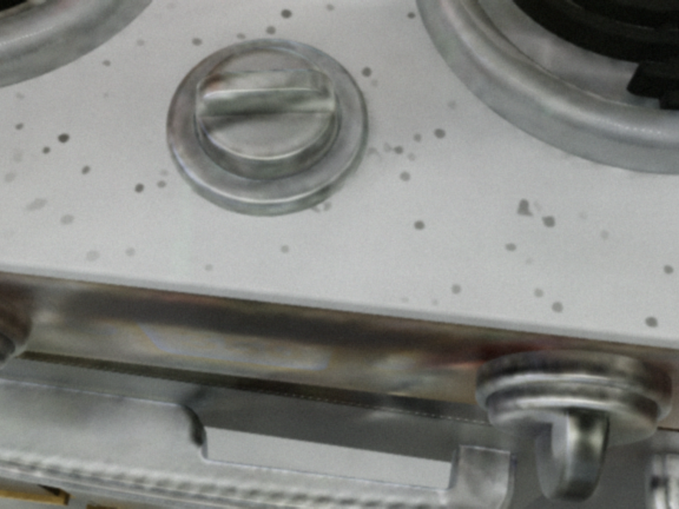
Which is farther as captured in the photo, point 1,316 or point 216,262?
point 1,316

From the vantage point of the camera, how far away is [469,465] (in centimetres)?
32.4

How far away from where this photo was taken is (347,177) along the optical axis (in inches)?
8.71

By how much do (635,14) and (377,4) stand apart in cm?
7.1

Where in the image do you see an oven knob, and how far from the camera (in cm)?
(573, 414), 23.6 cm

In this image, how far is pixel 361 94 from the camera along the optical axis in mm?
230

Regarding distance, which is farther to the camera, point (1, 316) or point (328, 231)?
point (1, 316)

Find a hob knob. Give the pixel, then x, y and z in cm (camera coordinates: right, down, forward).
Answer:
(255, 101), at (-2.1, -3.8, 21.3)

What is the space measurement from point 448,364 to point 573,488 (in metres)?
0.050

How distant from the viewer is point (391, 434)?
0.331 metres

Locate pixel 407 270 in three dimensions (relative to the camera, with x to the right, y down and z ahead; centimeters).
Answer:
(1.7, 0.4, 21.4)

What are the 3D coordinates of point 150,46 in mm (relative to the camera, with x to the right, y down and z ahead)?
(-53, -58, 241)

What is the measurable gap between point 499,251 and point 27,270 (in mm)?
118

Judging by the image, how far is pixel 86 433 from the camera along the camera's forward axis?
0.327 meters

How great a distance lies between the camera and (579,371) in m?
0.233

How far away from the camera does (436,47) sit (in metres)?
0.241

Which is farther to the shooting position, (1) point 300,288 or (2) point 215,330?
(2) point 215,330

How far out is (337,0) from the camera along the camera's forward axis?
0.248 meters

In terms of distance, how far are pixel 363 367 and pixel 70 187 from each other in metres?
0.106
